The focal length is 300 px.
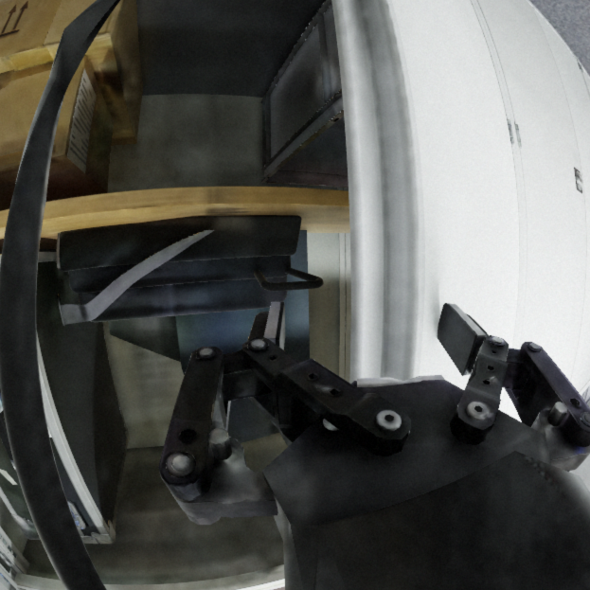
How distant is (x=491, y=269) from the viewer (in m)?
0.27

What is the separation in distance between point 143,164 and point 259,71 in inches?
18.44

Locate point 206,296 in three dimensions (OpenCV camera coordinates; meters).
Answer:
(-0.177, 0.004, 0.588)

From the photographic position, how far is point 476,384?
0.255ft

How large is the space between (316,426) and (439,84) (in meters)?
0.22

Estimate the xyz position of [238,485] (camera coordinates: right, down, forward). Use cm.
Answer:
(-1.4, 4.7, 6.4)

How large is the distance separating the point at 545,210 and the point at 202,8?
98.8 centimetres

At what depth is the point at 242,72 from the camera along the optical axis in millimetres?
728

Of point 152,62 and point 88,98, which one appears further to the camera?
point 152,62

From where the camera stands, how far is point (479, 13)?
459mm

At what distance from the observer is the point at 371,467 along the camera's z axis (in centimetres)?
6.2

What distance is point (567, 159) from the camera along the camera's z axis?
2.183 ft

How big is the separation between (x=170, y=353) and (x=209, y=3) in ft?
3.02

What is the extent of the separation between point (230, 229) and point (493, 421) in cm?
46.3

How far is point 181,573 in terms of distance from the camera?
17.44 inches

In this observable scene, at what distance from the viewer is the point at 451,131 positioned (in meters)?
0.17

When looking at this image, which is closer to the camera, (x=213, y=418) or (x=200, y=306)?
(x=213, y=418)

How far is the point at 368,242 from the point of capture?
0.13 metres

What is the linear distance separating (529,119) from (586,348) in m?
1.07

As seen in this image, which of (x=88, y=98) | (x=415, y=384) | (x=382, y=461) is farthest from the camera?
(x=88, y=98)

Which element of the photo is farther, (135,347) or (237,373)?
(135,347)

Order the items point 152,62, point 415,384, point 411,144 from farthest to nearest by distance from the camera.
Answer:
point 152,62
point 411,144
point 415,384

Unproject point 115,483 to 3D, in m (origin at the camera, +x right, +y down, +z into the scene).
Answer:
(-0.489, 0.508, 0.601)
